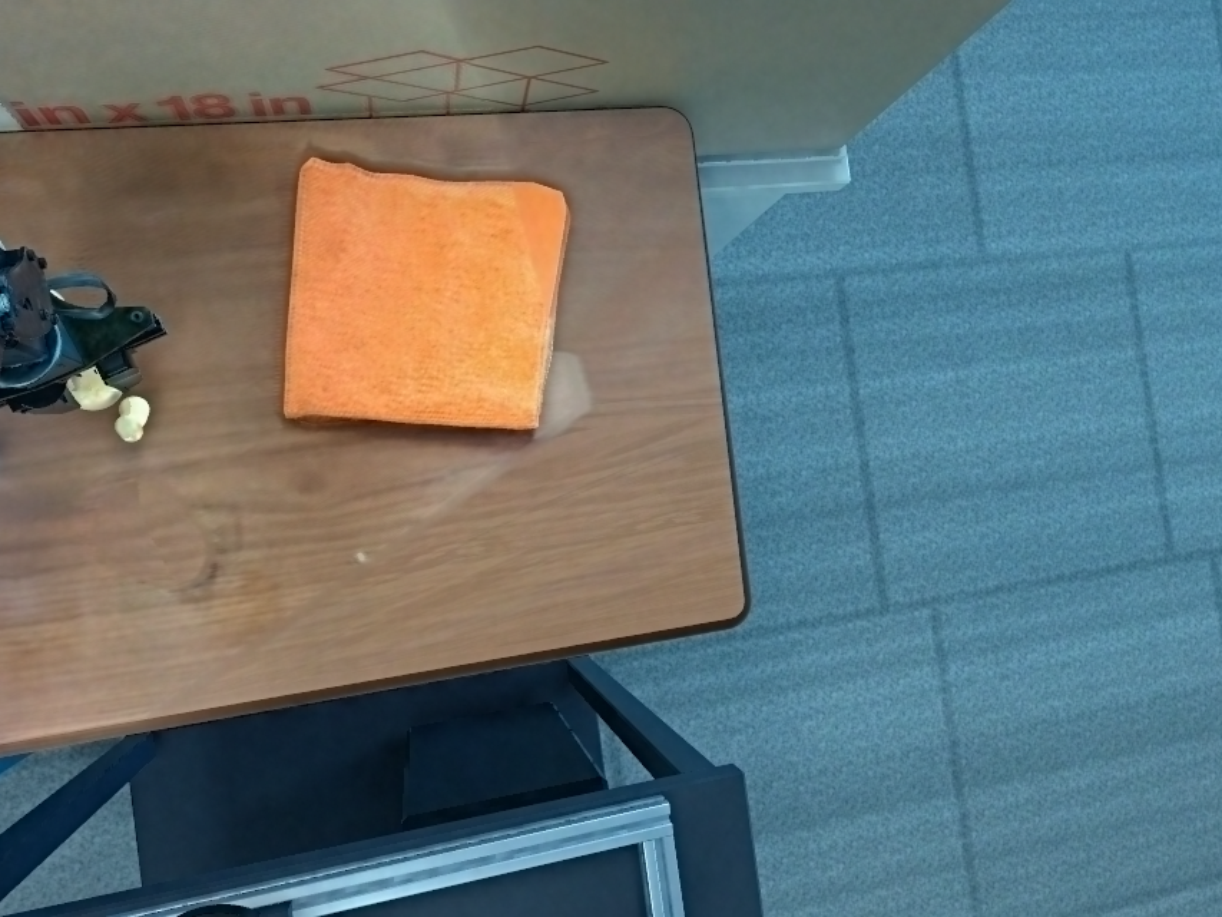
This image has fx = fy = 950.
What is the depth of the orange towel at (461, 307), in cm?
54.3
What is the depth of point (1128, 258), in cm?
150.9
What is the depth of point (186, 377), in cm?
53.3
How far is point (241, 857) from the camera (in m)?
1.033
